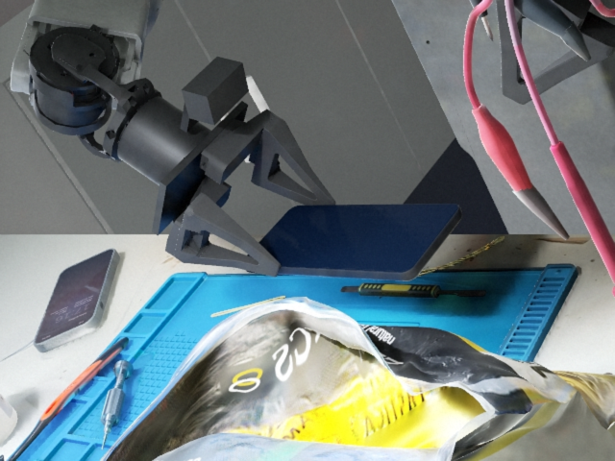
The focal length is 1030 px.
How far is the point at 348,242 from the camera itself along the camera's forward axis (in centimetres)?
72.3

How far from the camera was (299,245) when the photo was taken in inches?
29.60

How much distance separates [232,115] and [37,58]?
0.493 feet

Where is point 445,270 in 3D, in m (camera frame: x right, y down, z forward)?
(0.110, 0.032, 0.816)

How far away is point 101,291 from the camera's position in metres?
1.064

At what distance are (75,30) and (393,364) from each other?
1.374 ft

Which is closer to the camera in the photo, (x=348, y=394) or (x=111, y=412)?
(x=348, y=394)

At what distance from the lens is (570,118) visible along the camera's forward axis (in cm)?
92.4

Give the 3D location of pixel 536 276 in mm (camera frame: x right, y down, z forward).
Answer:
(169, 34, 757)

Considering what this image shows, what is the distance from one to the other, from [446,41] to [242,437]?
564 millimetres

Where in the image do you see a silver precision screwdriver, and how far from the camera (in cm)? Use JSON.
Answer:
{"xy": [111, 408], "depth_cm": 85.8}

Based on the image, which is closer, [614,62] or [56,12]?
[56,12]

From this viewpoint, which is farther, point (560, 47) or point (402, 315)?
point (560, 47)

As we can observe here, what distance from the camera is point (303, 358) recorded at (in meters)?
0.579

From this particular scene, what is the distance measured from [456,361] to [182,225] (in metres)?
0.300

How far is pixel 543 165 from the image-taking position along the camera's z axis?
0.982m

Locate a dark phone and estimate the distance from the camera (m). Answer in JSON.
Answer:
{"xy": [410, 239], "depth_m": 0.688}

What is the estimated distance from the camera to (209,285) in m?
0.987

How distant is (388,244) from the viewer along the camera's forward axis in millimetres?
696
